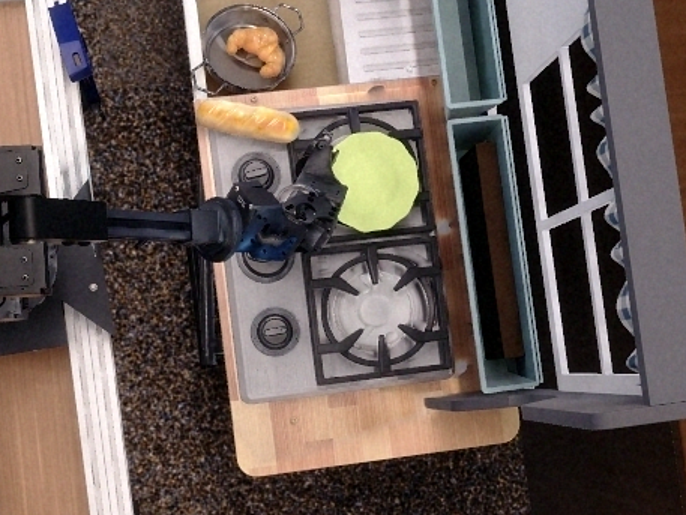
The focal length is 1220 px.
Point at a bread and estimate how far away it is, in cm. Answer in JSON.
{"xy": [266, 122], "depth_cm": 120.2}
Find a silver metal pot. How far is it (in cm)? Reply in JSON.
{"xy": [225, 66], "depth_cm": 128.2}
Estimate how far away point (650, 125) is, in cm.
74.0
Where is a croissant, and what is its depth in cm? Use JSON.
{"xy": [269, 53], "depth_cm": 127.7}
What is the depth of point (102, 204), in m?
0.864
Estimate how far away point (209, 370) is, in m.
1.745
